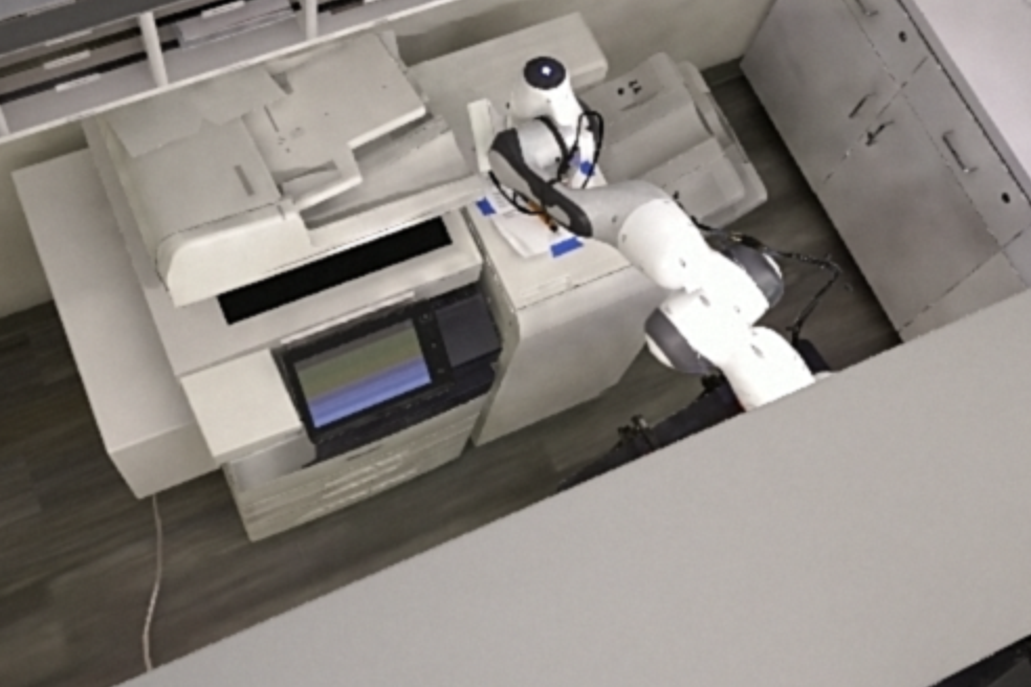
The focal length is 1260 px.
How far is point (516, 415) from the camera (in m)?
2.96
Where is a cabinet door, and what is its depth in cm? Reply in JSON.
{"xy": [812, 42], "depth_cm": 325.8}
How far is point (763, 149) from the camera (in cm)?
364.3
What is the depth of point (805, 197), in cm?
359.7
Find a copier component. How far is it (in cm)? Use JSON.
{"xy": [342, 120], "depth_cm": 213.8}
